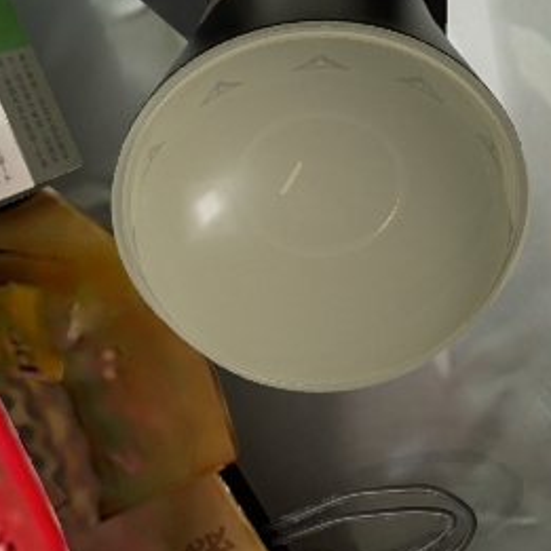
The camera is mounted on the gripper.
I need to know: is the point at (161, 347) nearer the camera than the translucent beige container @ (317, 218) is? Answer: No.
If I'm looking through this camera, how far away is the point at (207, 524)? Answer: 0.448 meters.
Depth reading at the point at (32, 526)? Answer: 0.360 meters.
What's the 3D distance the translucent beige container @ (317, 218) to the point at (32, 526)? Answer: 0.265 meters.
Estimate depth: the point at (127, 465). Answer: 0.454 meters.
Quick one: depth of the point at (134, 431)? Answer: 0.446 meters.
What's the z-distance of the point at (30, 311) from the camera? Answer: 0.444 meters.
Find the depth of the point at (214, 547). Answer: 0.451 meters.
